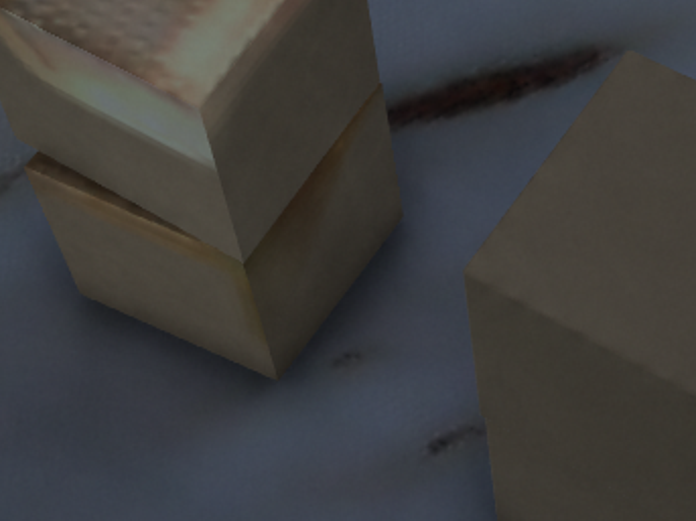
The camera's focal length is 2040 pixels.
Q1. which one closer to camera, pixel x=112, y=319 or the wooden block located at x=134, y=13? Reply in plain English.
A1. It's the wooden block located at x=134, y=13.

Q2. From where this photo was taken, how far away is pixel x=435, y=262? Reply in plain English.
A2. It's about 52.4 cm away.

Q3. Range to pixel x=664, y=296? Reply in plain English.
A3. Depth: 37.3 cm.

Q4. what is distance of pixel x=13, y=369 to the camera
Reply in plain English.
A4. Maybe 52.1 cm.

